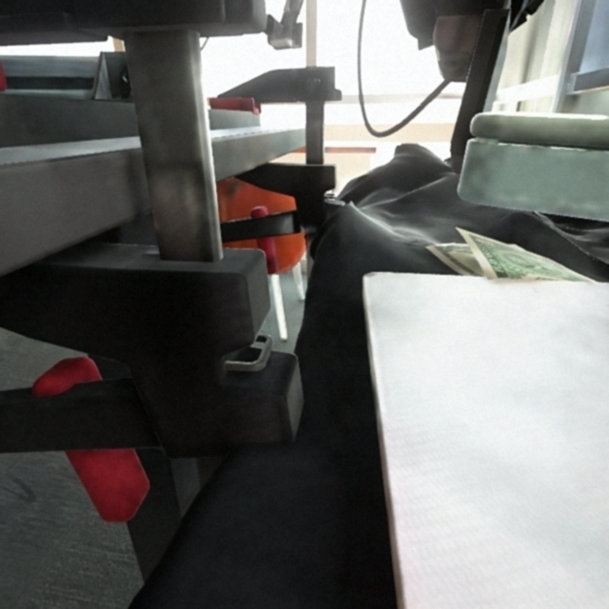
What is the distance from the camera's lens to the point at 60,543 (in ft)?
2.710

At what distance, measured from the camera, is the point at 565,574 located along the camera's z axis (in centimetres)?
6.5

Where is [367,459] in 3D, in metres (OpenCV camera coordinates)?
(0.016, 0.038, 0.099)

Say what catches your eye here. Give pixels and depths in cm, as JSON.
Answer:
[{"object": "small rounded box", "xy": [536, 156], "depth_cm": 8.7}, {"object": "folded banknote", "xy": [514, 257], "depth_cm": 20.6}]

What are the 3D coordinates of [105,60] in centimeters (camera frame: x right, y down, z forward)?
(-15.2, -18.7, 30.5)

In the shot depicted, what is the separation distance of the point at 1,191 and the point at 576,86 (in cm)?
138.8

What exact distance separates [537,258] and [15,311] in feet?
0.785

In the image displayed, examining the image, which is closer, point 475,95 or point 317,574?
point 317,574

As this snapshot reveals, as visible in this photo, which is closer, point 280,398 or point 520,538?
point 520,538

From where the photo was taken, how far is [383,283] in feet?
0.564

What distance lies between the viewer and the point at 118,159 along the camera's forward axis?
91 mm

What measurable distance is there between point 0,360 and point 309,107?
165.1cm

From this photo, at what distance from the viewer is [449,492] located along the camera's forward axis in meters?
0.078

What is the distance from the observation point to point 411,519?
0.073 metres

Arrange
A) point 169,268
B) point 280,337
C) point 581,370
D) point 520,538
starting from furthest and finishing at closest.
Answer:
point 280,337 > point 581,370 > point 169,268 > point 520,538

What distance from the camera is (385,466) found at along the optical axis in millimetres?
84

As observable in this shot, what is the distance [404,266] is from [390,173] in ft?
0.969

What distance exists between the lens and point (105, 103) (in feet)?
0.462
